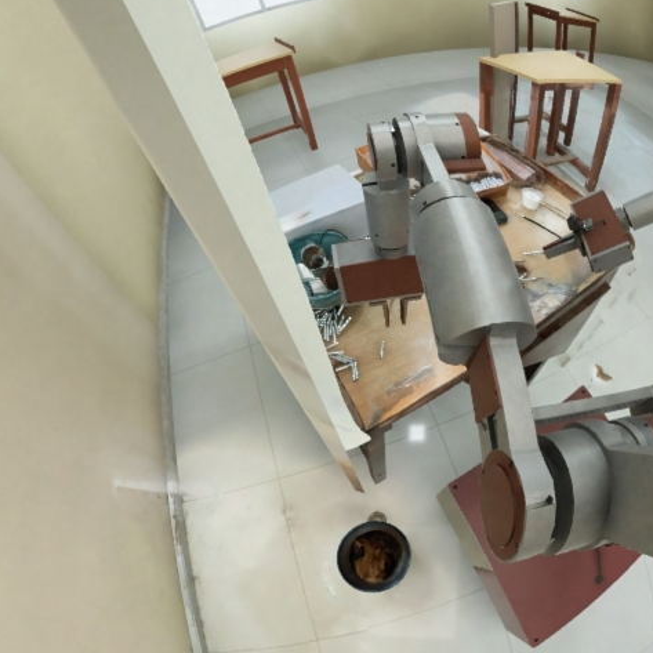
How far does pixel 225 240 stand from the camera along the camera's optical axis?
224mm

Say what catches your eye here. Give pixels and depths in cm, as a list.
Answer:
- dark blue waste bin [363, 548]: 99.7 cm

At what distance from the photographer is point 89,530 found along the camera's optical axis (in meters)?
0.738

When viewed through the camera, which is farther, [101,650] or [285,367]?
[101,650]

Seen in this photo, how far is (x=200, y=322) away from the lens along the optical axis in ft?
5.886

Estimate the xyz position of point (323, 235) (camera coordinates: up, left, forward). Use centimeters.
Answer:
(17.2, 0.3, 66.9)

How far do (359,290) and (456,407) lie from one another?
102.6 cm

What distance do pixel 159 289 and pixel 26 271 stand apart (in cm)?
107.5

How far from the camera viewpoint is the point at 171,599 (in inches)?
36.64

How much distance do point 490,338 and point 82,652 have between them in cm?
107.0

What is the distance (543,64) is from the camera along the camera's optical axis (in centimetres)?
131.9

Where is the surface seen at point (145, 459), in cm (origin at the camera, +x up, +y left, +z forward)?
(-50.5, 68.7, 119.4)

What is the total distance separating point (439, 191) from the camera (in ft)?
0.850

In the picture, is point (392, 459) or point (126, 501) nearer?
point (126, 501)

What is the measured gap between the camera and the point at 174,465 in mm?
1350

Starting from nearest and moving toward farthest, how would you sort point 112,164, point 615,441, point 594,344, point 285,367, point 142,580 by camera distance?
point 615,441 → point 285,367 → point 142,580 → point 594,344 → point 112,164

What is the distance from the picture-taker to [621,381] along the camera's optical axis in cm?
122.3

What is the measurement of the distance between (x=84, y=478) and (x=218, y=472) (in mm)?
599
